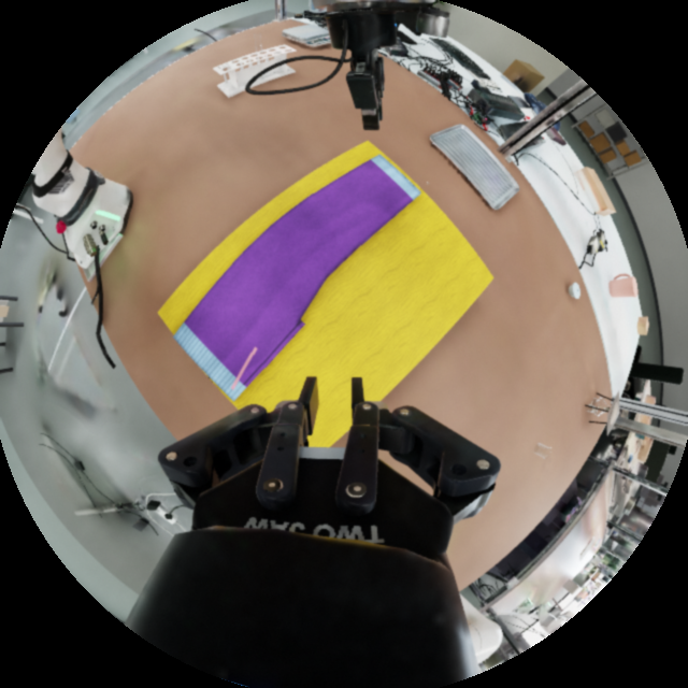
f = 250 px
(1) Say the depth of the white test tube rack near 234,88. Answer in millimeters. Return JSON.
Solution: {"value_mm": 361}
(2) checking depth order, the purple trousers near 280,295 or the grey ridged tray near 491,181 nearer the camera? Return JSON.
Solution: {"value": "purple trousers"}
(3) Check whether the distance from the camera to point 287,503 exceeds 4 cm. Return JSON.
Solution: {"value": true}
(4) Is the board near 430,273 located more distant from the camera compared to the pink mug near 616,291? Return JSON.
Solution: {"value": false}
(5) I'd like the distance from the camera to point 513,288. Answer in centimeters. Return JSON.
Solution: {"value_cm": 49.3}
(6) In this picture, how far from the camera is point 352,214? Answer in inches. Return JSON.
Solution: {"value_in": 13.8}
